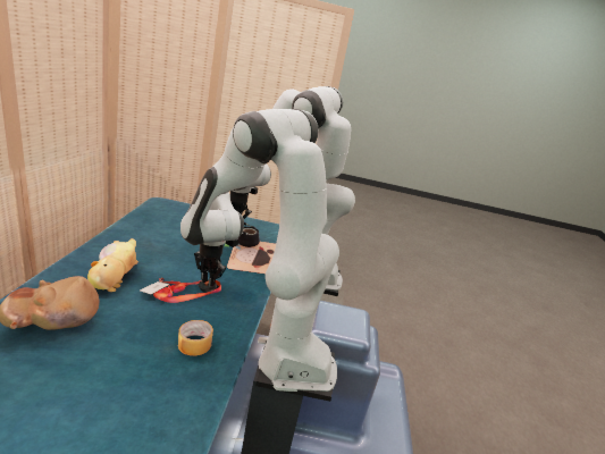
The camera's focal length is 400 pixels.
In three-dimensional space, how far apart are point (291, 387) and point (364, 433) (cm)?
51.5 cm
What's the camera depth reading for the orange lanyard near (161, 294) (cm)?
131.5 cm
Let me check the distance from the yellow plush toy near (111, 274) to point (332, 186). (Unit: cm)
77.1 cm
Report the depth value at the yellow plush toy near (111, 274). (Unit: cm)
128.2 cm
